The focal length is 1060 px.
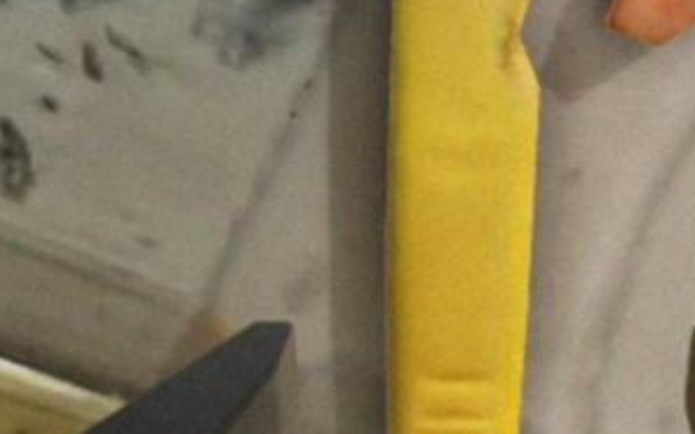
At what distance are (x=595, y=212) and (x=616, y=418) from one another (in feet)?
0.14

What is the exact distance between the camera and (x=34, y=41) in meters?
0.17

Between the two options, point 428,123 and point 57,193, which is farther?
point 57,193

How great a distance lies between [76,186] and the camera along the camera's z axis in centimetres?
17.8

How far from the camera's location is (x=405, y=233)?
0.17 meters

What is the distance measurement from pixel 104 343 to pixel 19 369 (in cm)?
1.7

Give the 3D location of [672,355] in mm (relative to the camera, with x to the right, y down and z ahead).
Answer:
(59, 25, 187)

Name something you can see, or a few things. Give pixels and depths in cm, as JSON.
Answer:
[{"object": "yellow handled knife", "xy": [487, 195], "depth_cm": 16.1}]

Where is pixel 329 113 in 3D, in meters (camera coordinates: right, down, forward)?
(-0.003, -0.017, 0.171)

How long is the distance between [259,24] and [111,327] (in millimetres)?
62

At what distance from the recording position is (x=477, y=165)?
6.26 inches

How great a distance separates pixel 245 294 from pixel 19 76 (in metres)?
0.05

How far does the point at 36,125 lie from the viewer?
6.85 inches

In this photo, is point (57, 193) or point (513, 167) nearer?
point (513, 167)

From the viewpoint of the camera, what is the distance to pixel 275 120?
172 millimetres

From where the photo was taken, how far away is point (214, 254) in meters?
0.18

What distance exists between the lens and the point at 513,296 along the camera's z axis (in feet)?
0.56
